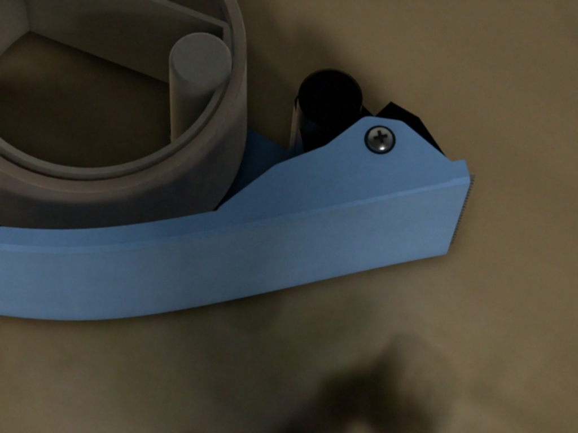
Query: Of the spot at (549, 50) and the spot at (386, 184), which is a longer way from the camera?
Result: The farther one is the spot at (549, 50).
Query: Give me the range from the camera to the blue tape dispenser @ (373, 185).
Result: 19.9 inches.
Query: What is the depth value of the spot at (538, 25)?
Result: Maybe 23.2 inches.
Query: Work out how far the spot at (433, 130) is from the camera's viewpoint.
Result: About 22.6 inches.
Query: From this vantage point, how far off is the spot at (458, 282)?
Result: About 21.9 inches.
